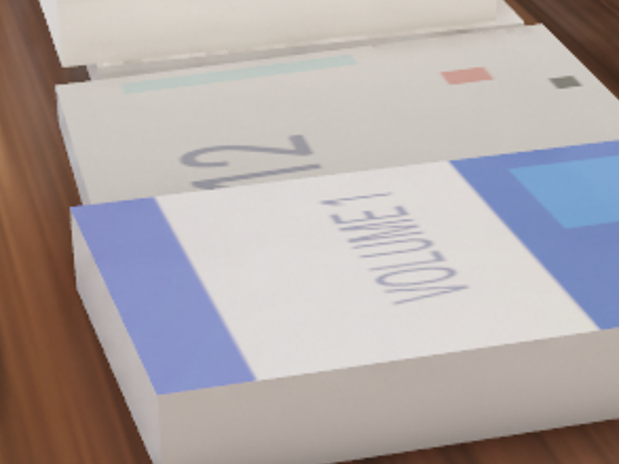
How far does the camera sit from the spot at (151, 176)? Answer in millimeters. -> Roughly 788 mm.
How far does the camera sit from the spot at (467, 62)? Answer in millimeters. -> Roughly 887 mm.
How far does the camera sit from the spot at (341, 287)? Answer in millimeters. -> Roughly 664 mm.
